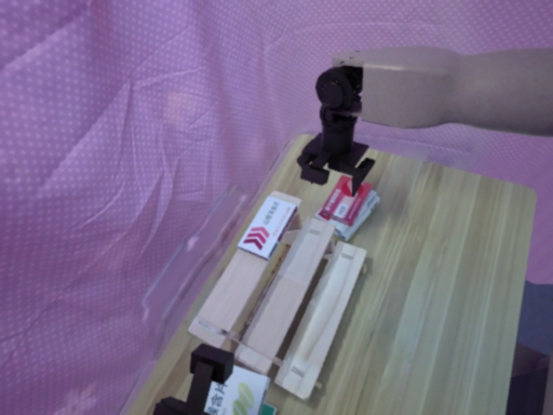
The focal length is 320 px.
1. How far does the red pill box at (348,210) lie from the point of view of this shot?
approx. 70.6 centimeters
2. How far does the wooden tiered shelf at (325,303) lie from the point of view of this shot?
approx. 62.5 centimeters
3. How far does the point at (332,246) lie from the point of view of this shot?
approx. 65.1 centimeters
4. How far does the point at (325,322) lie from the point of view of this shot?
approx. 60.5 centimeters
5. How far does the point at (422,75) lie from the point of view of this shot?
approx. 41.0 centimeters
